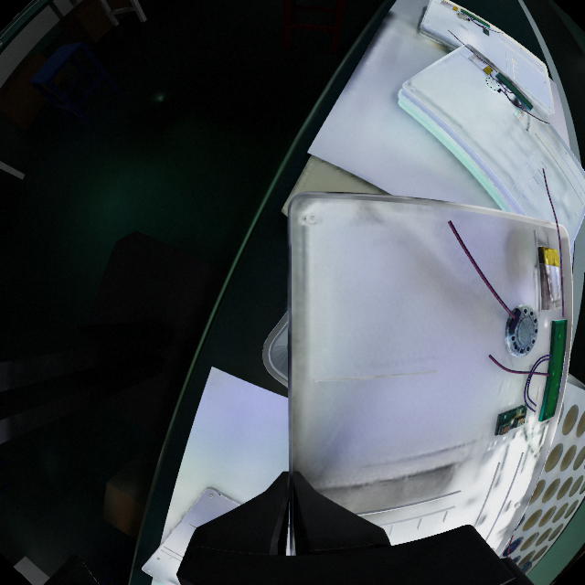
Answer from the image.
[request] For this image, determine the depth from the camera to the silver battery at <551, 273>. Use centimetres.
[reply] Around 11 cm
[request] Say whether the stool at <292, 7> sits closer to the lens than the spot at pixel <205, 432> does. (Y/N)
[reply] N
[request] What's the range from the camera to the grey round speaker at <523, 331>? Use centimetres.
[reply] Around 11 cm
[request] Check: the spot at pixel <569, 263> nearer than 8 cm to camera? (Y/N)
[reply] N
